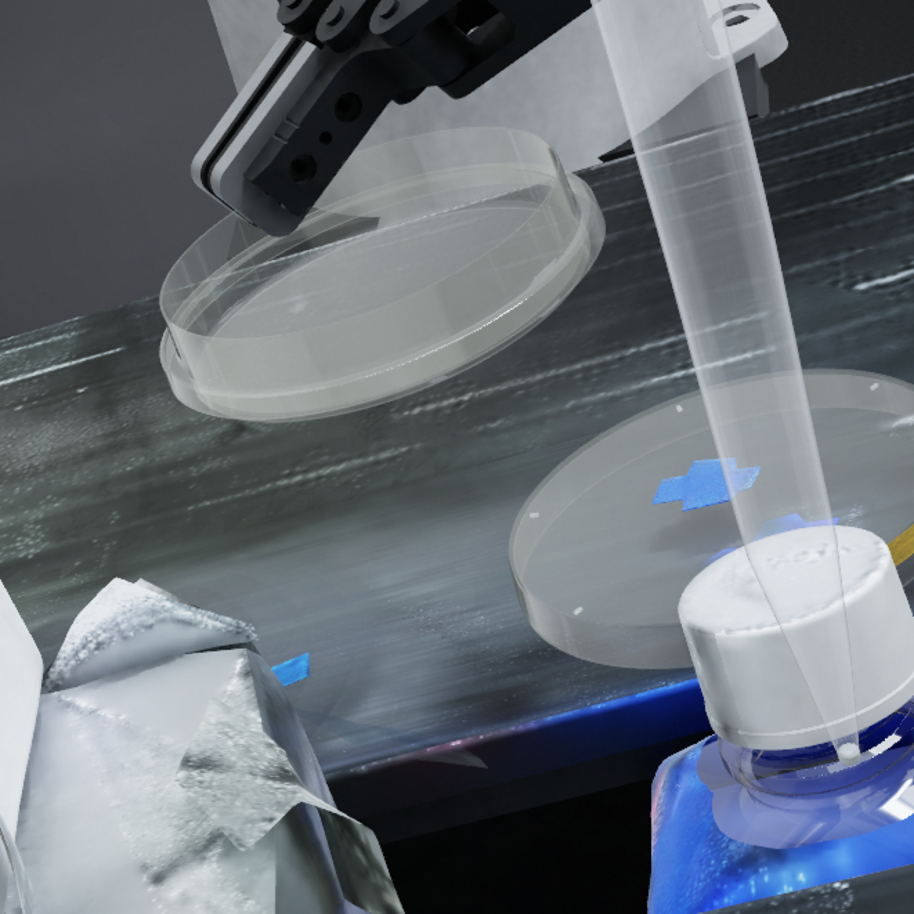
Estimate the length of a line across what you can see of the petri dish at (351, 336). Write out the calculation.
True size ~ 9.3 cm
Edge pixels: (167, 380), (580, 178)
Size in pixels = sqrt((580 - 167)**2 + (380 - 178)**2) = 460 px
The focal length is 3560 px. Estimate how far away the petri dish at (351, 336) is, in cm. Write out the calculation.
Distance = focal length * true size / size in pixels = 3560 * 9.3 / 460 = 72.0 cm
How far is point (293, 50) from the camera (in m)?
0.758
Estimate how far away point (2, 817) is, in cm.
48.4
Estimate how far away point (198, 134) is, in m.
1.548
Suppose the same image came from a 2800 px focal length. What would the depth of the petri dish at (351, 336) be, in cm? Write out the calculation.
Distance = focal length * true size / size in pixels = 2800 * 9.3 / 460 = 56.6 cm
